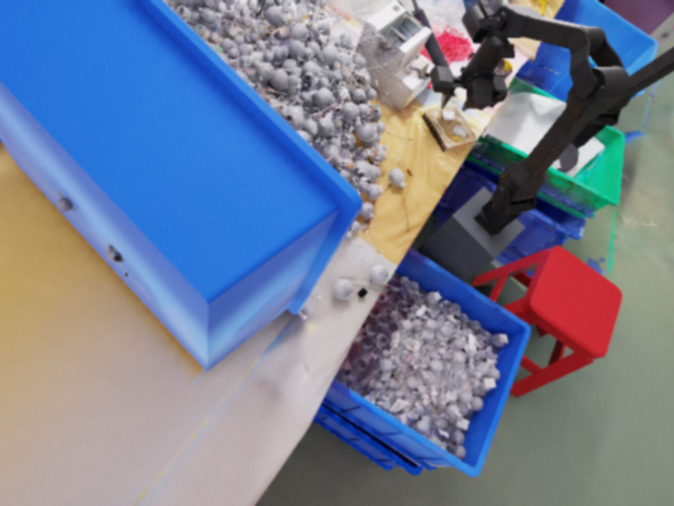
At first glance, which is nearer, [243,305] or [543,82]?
[243,305]

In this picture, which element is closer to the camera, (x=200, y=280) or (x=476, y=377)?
(x=200, y=280)

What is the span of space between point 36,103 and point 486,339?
109.2 centimetres

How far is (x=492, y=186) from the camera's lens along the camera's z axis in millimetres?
1640

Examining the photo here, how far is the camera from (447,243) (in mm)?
1116

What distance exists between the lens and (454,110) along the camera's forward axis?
1157 millimetres

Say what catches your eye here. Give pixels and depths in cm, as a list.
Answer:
- blue bin (433,282): 119.7 cm
- blue crate (228,200): 47.3 cm
- red stool (582,297): 138.5 cm

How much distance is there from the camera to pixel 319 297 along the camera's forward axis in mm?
843

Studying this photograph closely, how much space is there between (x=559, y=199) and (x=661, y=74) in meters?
0.643

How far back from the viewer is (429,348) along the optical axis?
1.125 m

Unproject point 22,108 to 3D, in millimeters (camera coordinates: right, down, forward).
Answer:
(-325, -149, 471)

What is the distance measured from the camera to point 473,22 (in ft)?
3.153

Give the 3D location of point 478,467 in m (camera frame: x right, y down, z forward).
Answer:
(0.306, 0.464, 0.970)

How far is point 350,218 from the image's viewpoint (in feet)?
1.677

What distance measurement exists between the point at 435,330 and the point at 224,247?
2.694 ft

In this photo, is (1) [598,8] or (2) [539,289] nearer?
(2) [539,289]

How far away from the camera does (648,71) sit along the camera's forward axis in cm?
104.8

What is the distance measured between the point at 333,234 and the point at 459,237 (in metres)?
0.592
